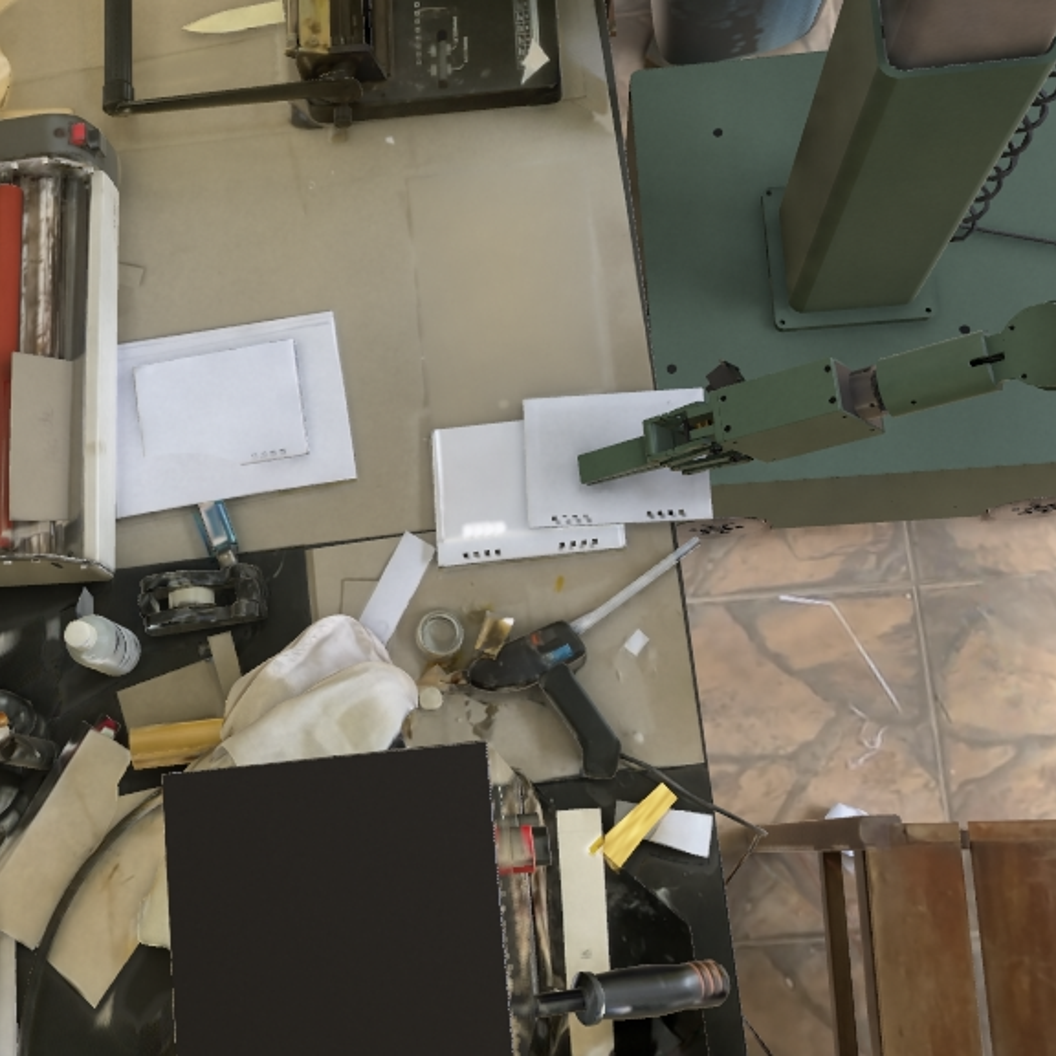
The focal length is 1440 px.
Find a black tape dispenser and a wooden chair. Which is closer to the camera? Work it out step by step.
Black tape dispenser: pixel (239, 598), depth ≈ 119.6 cm
Wooden chair: pixel (1031, 1022), depth ≈ 138.8 cm
Compare the depths: 119.6 < 138.8
Answer: black tape dispenser
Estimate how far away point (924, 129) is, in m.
1.269
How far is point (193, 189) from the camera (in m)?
1.316
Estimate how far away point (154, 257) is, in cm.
130.6
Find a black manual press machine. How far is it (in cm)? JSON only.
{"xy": [475, 50], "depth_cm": 127.2}
